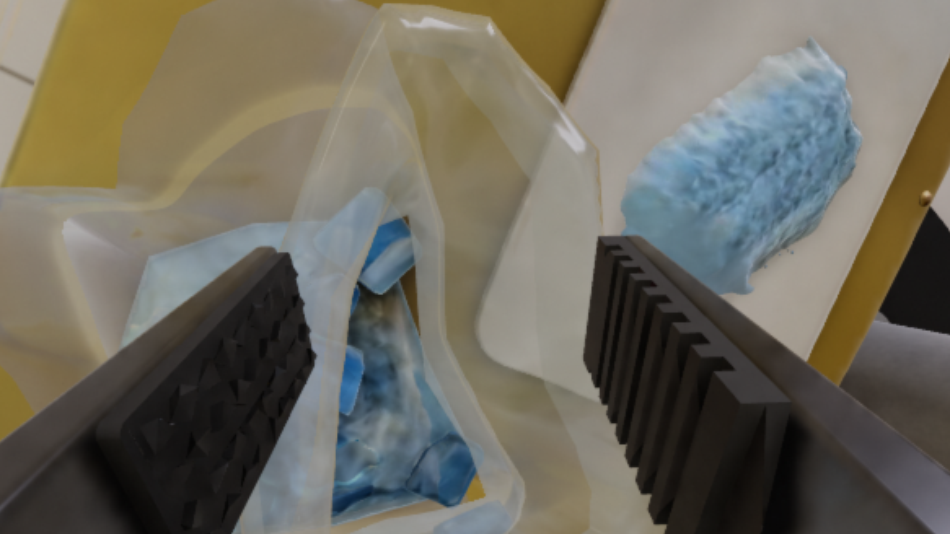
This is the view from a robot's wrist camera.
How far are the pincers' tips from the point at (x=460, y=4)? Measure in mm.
171 millimetres
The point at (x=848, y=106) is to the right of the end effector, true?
yep
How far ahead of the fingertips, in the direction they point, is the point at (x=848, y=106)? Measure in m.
0.164 metres
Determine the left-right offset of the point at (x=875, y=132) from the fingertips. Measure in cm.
right: 23.3 centimetres
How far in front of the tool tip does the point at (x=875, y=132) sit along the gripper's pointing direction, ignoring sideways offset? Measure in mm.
182 millimetres
